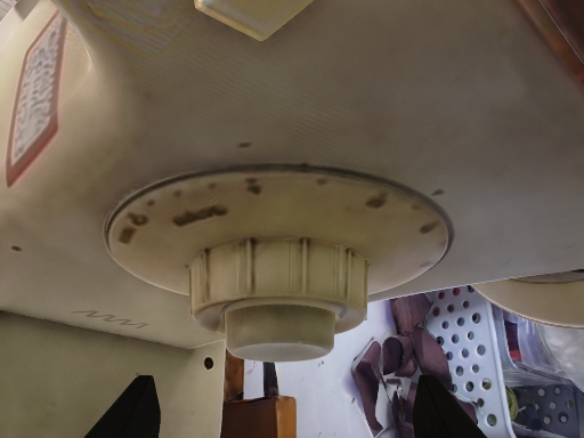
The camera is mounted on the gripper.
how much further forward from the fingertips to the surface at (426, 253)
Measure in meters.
approximately 0.022 m

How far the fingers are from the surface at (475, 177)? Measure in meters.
approximately 0.060 m

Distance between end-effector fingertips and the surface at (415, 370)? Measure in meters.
approximately 0.359 m

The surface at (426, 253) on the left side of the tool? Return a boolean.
false

